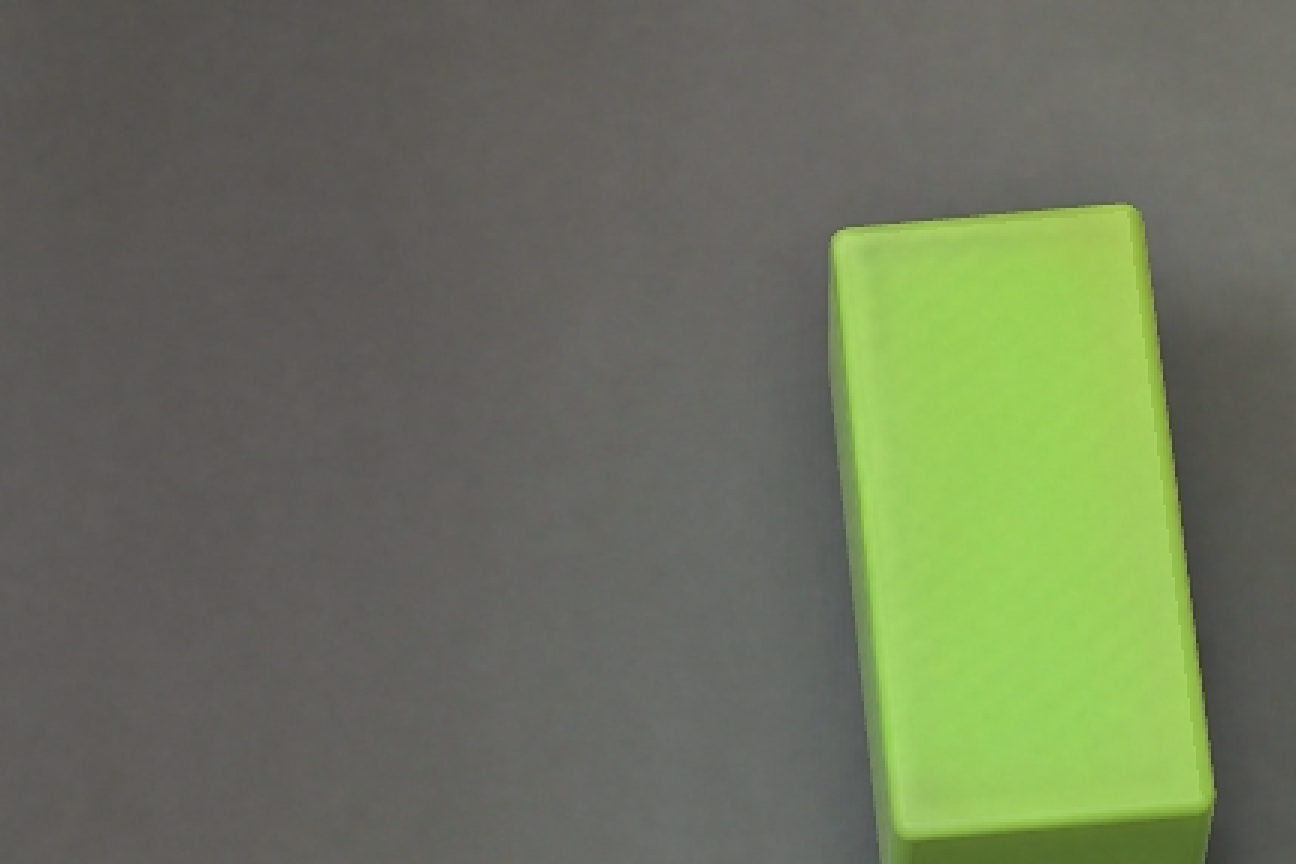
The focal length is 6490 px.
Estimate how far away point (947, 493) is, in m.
0.61
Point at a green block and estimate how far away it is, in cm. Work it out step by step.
Position in the image: (1004, 663)
Edges: (852, 590), (1183, 555)
Size in pixels = sqrt((1183 - 852)**2 + (590 - 555)**2) = 333 px
True size ~ 3.2 cm
Depth = focal length * true size / size in pixels = 6490 * 3.2 / 333 = 62.4 cm
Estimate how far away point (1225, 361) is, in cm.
64.6
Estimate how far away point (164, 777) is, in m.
0.63
